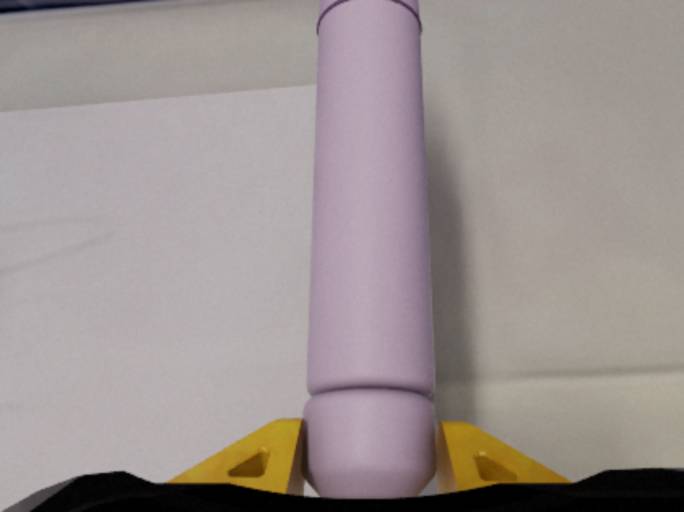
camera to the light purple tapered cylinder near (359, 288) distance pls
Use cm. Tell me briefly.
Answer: 11.6 cm, roughly.
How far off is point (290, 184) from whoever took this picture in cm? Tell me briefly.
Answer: The camera is 26.7 cm from point (290, 184).
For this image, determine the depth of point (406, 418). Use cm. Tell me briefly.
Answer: Looks like 10.9 cm.
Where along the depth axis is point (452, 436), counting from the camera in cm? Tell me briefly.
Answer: About 10.7 cm from the camera.
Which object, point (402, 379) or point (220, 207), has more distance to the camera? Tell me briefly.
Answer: I'd go with point (220, 207).
